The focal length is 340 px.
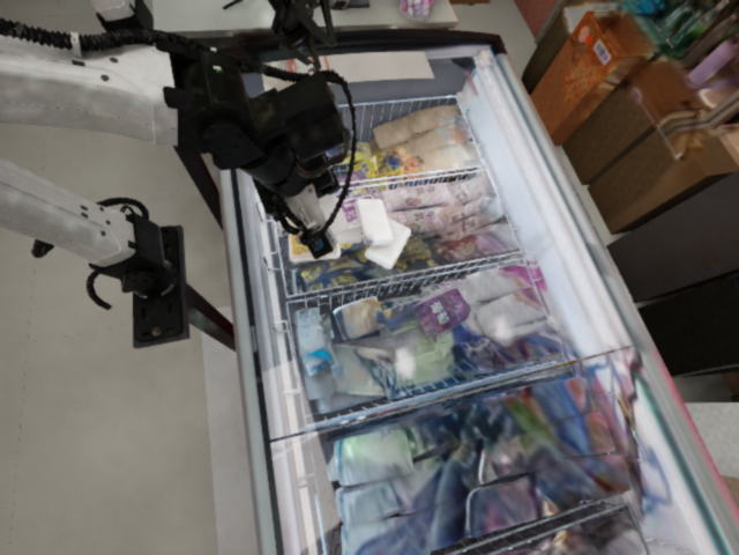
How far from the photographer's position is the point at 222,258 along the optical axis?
1.472 meters

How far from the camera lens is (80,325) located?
1.309 meters

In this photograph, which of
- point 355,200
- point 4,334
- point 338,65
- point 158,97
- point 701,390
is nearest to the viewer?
point 158,97

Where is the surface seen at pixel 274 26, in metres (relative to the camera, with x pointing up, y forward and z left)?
(0.450, 0.612, 0.171)

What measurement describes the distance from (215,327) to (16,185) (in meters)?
0.559

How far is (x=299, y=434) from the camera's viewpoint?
1.824ft

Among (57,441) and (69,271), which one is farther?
(69,271)

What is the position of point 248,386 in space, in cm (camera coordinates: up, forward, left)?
(-18.4, 57.7, 20.4)

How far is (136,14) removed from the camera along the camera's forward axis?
58.7cm

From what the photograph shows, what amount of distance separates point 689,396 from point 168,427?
2158mm

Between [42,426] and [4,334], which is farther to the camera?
[4,334]

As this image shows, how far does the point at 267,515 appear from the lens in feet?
1.696

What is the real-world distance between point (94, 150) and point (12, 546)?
1.520 meters

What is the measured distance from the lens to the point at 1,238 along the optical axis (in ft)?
4.556

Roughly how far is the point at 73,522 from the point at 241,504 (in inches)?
20.53

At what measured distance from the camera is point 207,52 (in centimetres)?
29.6

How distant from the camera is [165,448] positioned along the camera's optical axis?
3.944 feet
